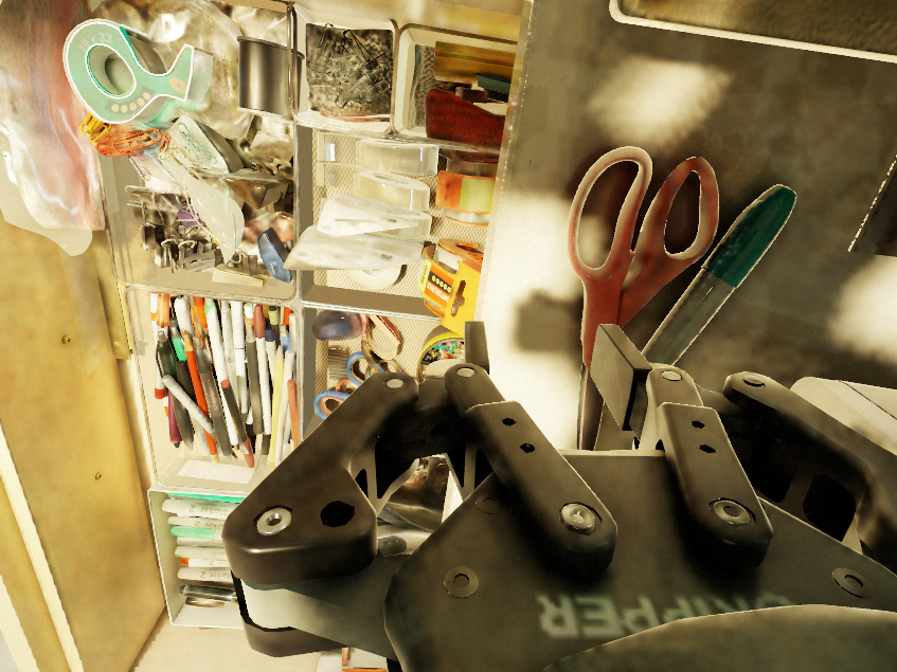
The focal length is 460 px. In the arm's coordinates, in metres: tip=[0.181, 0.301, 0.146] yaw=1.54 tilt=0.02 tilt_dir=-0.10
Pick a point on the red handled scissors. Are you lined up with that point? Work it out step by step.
Red handled scissors: at (649, 273)
Where the gripper would land: (510, 272)
Error right in the image ≈ 0.072 m
Error up in the image ≈ 0.006 m
Image right, in the arm's axes = (cos(yaw), sin(yaw)) = (cos(1.54), sin(1.54)) = (0.031, 1.000)
Image up, in the arm's axes = (-sin(yaw), cos(yaw)) = (-1.000, 0.031)
Move = error right * image right + error up * image up = 0.072 * (0.031, 1.000) + 0.006 * (-1.000, 0.031) = (-0.004, 0.072) m
New position = tip + move = (0.181, 0.301) + (-0.004, 0.072) = (0.177, 0.373) m
Length of the move = sqrt((-0.004)^2 + 0.072^2) = 0.072 m
Lined up (within 0.02 m)? 0.072 >= 0.02, so no
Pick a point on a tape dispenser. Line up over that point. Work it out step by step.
Tape dispenser: at (184, 82)
Where the gripper would land: (510, 272)
Error right in the image ≈ -0.218 m
Error up in the image ≈ 0.089 m
Image right, in the arm's axes = (cos(yaw), sin(yaw)) = (cos(1.54), sin(1.54)) = (0.031, 1.000)
Image up, in the arm's axes = (-sin(yaw), cos(yaw)) = (-1.000, 0.031)
Move = error right * image right + error up * image up = -0.218 * (0.031, 1.000) + 0.089 * (-1.000, 0.031) = (-0.096, -0.215) m
New position = tip + move = (0.181, 0.301) + (-0.096, -0.215) = (0.085, 0.086) m
Length of the move = sqrt((-0.096)^2 + (-0.215)^2) = 0.235 m
Lined up to begin with (within 0.02 m)? 0.235 >= 0.02, so no
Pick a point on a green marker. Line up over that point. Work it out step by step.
Green marker: at (700, 295)
Where the gripper would land: (510, 272)
Error right in the image ≈ 0.101 m
Error up in the image ≈ -0.005 m
Image right, in the arm's axes = (cos(yaw), sin(yaw)) = (cos(1.54), sin(1.54)) = (0.031, 1.000)
Image up, in the arm's axes = (-sin(yaw), cos(yaw)) = (-1.000, 0.031)
Move = error right * image right + error up * image up = 0.101 * (0.031, 1.000) + (-0.005) * (-1.000, 0.031) = (0.008, 0.101) m
New position = tip + move = (0.181, 0.301) + (0.008, 0.101) = (0.189, 0.402) m
Length of the move = sqrt(0.008^2 + 0.101^2) = 0.101 m
Lined up to begin with (within 0.02 m)? 0.101 >= 0.02, so no
